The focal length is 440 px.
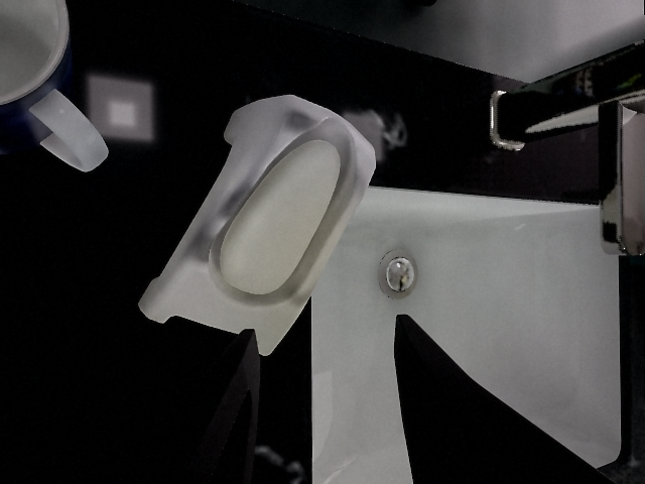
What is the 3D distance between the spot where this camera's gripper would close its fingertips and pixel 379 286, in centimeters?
43.5

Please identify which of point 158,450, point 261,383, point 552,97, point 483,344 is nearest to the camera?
point 158,450

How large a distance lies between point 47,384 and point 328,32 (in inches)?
11.59

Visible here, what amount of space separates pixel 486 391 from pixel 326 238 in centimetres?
18.2

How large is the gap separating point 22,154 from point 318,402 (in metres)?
0.355

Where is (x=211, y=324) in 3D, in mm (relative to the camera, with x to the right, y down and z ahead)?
(-63, 47, 249)

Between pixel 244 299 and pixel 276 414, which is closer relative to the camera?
pixel 244 299

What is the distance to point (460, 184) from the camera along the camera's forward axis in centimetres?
38.9

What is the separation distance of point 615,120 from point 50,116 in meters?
0.348

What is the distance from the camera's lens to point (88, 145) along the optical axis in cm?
18.2

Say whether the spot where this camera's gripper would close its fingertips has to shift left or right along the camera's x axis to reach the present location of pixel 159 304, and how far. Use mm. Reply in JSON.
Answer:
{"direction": "left", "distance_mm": 90}

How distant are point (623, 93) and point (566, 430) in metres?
0.450

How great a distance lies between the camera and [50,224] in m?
0.241

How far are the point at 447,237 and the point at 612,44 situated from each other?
4.500ft

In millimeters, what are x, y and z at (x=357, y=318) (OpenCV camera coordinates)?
(41, 90, 516)

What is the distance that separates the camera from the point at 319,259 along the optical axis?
0.832 ft

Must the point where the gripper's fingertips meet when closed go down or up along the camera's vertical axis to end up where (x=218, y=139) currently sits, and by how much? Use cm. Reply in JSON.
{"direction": "up", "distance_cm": 9.2}

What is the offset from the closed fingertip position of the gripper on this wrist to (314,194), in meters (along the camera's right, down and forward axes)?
(-0.005, -0.051, 0.117)

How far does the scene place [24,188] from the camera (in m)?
0.235

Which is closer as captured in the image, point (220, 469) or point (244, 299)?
point (220, 469)

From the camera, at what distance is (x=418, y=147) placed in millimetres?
367

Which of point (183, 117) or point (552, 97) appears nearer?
point (183, 117)

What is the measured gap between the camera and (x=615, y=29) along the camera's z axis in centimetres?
148.4

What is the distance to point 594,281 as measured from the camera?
1.812ft

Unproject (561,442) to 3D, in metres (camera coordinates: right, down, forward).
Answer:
(0.309, 0.258, 0.563)

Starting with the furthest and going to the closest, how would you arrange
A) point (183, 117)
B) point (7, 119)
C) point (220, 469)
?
point (183, 117)
point (7, 119)
point (220, 469)

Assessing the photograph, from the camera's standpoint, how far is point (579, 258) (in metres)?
0.564
